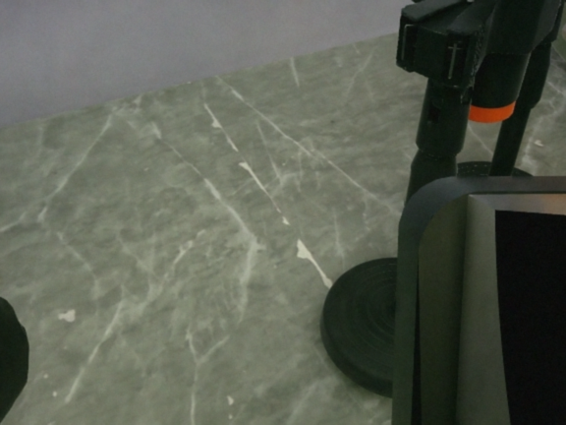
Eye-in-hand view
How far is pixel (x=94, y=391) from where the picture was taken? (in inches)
15.0 inches.
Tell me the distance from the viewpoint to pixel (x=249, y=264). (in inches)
18.1 inches.
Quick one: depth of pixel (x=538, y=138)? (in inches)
22.7 inches.
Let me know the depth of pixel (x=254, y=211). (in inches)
19.9 inches.
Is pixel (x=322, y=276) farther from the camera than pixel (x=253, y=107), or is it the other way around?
Pixel (x=253, y=107).
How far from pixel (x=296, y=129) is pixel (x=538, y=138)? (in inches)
9.1 inches.
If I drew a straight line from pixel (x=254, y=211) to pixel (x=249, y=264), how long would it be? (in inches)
2.4 inches.
